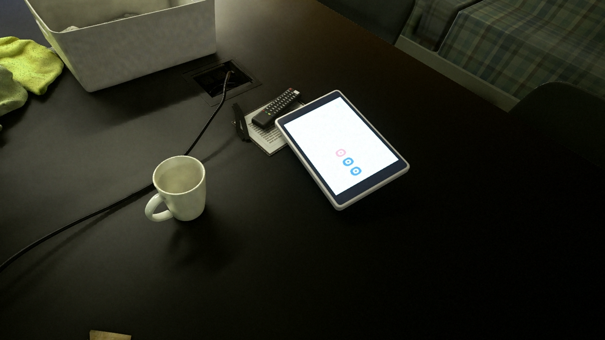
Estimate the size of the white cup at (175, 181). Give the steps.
Real size: about 11.5 cm
Endpoints: (175, 156), (175, 218)
Apparent size = 218 - 156 = 62 px
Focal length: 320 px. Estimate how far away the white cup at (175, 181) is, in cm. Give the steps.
Depth = focal length * real size / apparent size = 320 * 11.5 / 62 = 59.4 cm
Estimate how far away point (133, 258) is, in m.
0.538
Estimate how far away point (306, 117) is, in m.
0.741
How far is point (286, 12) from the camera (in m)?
1.163
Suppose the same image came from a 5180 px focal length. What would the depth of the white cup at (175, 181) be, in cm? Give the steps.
Depth = focal length * real size / apparent size = 5180 * 11.5 / 62 = 960.8 cm
